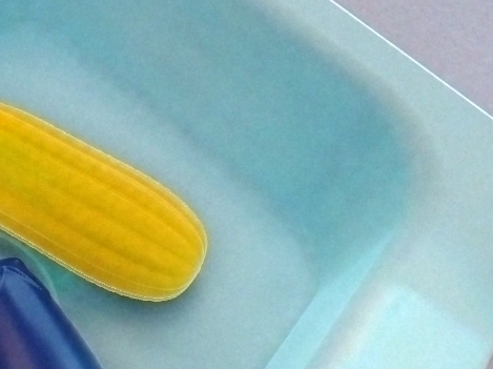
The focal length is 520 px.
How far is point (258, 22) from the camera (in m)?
0.142
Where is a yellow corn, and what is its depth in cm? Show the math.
Pixel: (29, 187)
Edges: (29, 245), (85, 143)
Apparent size = √((85 - 29)² + (245 - 143)²) = 116 px
True size ≈ 3.1 cm
Distance from the camera = focal length × true size / apparent size = 520 × 3.1 / 116 = 13.9 cm
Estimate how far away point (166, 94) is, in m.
0.181
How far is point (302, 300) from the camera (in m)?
0.166
